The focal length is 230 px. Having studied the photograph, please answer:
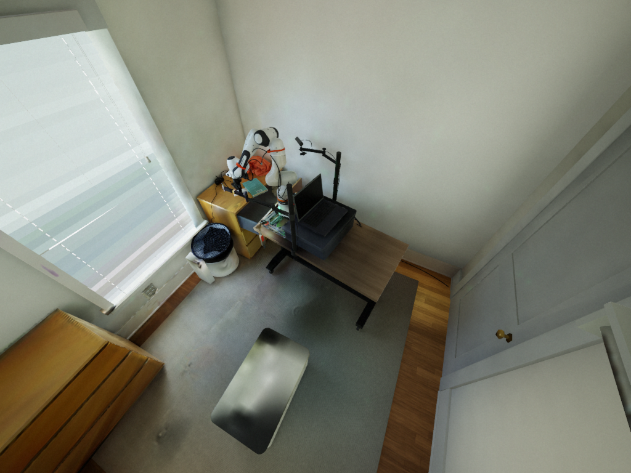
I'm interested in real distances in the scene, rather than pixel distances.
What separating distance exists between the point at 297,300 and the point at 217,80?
7.103 feet

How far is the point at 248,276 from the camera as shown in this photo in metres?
2.564

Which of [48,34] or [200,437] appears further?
[200,437]

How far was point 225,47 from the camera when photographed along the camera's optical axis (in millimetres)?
2007

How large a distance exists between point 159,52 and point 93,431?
2579 millimetres

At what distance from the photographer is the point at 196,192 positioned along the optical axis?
226.6 centimetres

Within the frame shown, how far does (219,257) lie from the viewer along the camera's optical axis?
2.275m

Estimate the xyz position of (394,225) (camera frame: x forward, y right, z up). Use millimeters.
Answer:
(2489, 844, 121)

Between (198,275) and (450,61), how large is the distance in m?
2.745

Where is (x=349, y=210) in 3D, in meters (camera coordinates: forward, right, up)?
(1.942, 0.284, 0.218)

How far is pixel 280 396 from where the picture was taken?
5.149 ft

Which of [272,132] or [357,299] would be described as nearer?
[272,132]

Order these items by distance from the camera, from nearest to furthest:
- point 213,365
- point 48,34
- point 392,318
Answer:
1. point 48,34
2. point 213,365
3. point 392,318

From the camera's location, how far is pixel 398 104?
1698mm

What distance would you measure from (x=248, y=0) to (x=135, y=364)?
9.011 feet

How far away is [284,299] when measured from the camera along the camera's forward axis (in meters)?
2.399

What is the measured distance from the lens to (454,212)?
6.797ft

